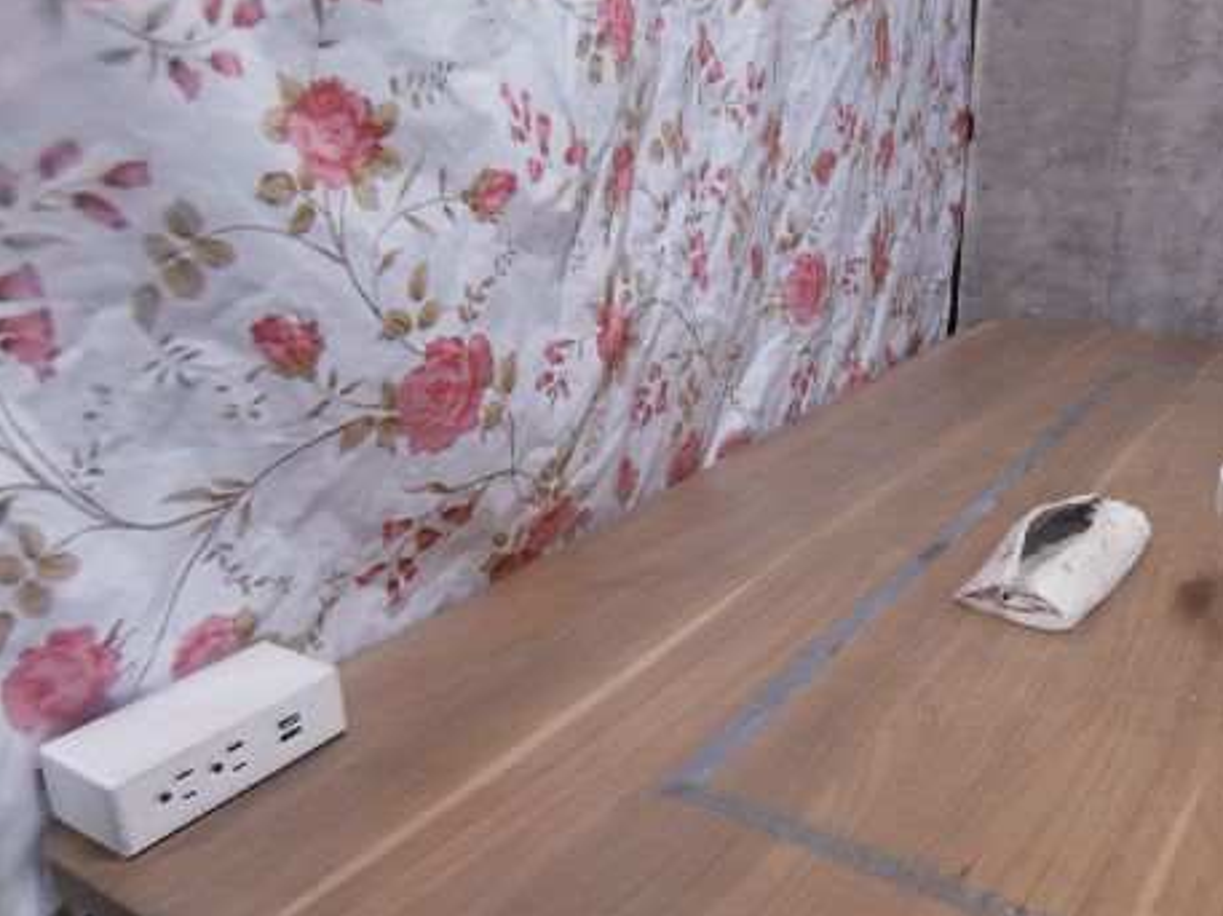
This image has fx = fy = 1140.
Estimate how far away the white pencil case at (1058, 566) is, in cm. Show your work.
True size ≈ 8.6 cm
Opposite edges: (1011, 526), (1102, 603)
Apparent size = √((1102 - 1011)² + (603 - 526)²) = 119 px
Depth = focal length × true size / apparent size = 1140 × 8.6 / 119 = 82.4 cm
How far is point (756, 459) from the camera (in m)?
1.149
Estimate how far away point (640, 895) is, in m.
0.553
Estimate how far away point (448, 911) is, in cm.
54.4
